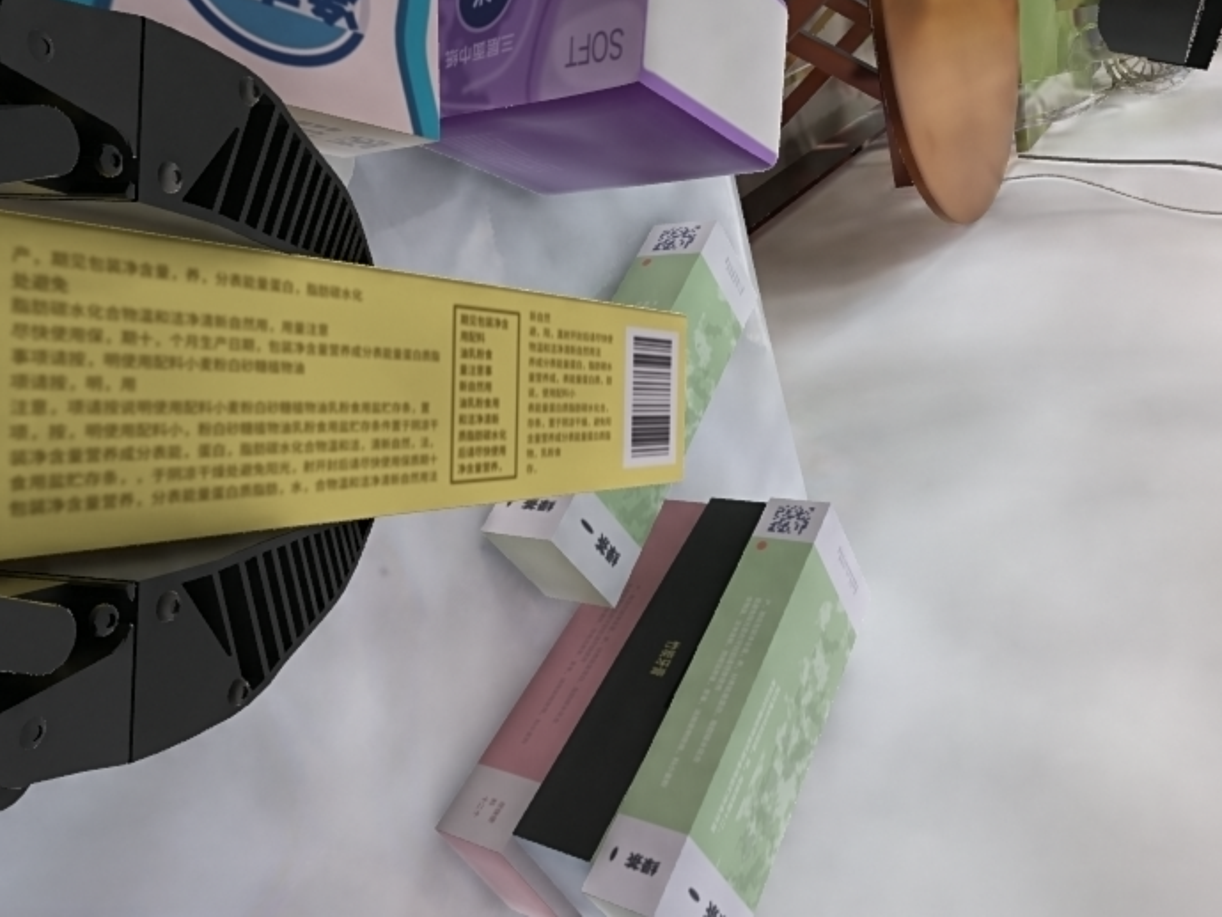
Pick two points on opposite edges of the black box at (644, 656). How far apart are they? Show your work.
Physical size ~ 17.1 cm
Endpoints: (555, 884), (699, 516)
Apparent size = sqrt((699 - 555)**2 + (884 - 516)**2) = 395 px
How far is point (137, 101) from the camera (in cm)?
11.4
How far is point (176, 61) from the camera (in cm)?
12.1
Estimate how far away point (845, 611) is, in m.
0.452
